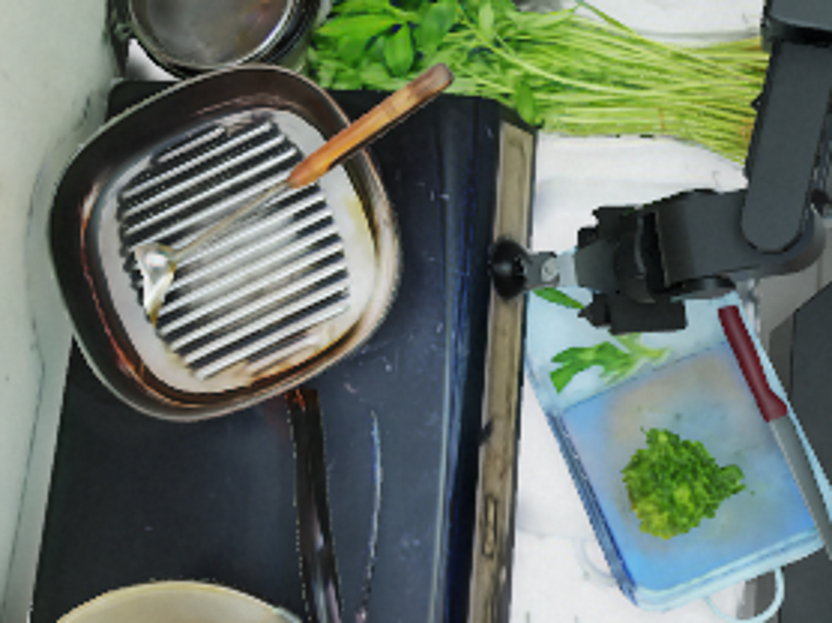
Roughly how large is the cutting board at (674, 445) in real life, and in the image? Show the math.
Physical span: about 17.1 cm
Edge pixels: (643, 371), (729, 571)
Apparent span = sqrt((729 - 643)^2 + (571 - 371)^2) = 218 px
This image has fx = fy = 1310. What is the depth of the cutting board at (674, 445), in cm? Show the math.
Depth = focal length * physical span / apparent span = 1310 * 17.1 / 218 = 102.8 cm
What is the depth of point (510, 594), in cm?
106.6
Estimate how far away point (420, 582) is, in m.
1.006
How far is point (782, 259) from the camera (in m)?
0.904
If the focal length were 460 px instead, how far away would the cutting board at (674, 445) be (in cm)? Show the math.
Depth = focal length * physical span / apparent span = 460 * 17.1 / 218 = 36.1 cm
